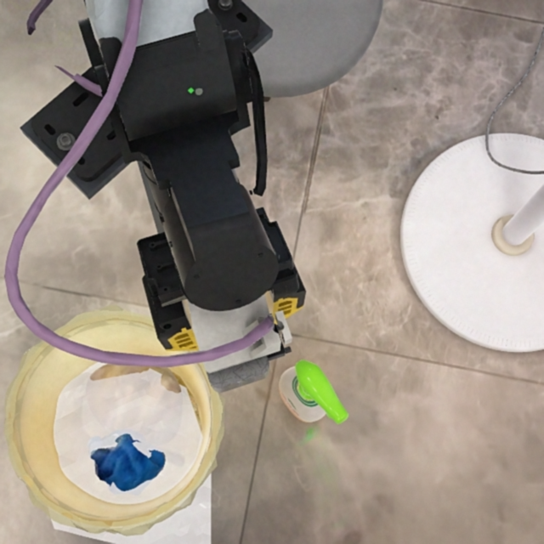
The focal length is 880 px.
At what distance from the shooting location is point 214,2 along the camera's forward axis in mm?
736

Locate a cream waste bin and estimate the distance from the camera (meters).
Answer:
(48, 482), 1.047 meters

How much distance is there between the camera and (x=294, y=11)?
1.136 metres

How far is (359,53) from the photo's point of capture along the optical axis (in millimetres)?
1147

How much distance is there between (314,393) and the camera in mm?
1102

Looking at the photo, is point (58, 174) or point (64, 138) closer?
point (58, 174)

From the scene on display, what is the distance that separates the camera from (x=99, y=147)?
0.702 metres

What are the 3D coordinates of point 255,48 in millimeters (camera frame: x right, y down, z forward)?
(-14, -189, 744)

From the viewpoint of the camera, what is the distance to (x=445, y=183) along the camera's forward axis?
54.48 inches

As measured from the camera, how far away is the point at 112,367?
118.9cm

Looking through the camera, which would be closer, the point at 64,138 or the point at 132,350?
the point at 64,138

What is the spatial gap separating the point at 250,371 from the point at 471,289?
82.2cm

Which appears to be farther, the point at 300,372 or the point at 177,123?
the point at 300,372

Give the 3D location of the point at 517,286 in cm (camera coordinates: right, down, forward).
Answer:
(37.4, 2.3, 134.7)

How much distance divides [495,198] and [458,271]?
0.133 m

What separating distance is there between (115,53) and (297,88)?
2.257 ft

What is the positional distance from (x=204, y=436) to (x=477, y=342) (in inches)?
17.84

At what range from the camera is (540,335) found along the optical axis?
1.338m
